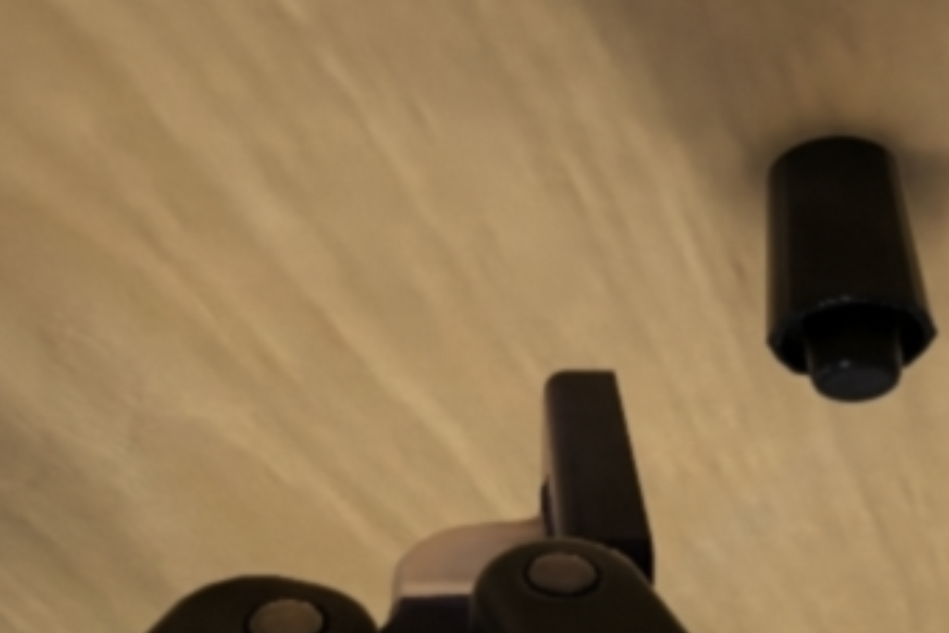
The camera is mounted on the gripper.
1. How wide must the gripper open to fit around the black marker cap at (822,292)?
approx. 0.017 meters
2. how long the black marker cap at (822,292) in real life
approx. 0.030 meters
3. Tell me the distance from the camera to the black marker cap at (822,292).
approx. 0.184 meters
